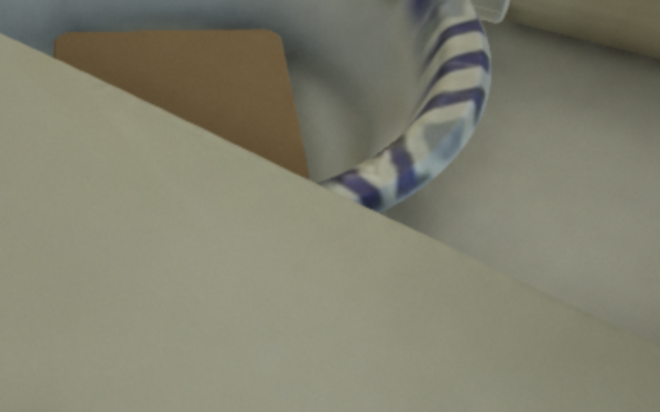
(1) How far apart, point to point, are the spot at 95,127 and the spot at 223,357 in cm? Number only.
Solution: 6.7
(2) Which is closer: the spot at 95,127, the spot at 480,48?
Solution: spot at 95,127
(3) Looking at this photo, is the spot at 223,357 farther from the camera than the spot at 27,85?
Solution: no
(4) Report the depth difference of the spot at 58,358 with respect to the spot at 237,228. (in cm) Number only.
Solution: -2.9
